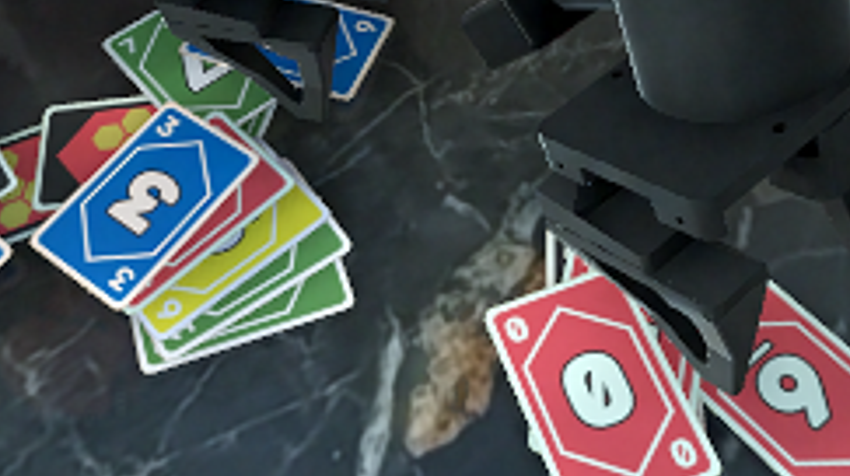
**Question:** If you measured the blue card near (x=173, y=197) with a tape, what would you get along its longest side?
[a] 8.6 cm
[b] 28.1 cm
[c] 4.8 cm
[d] 15.6 cm
**Answer:** a

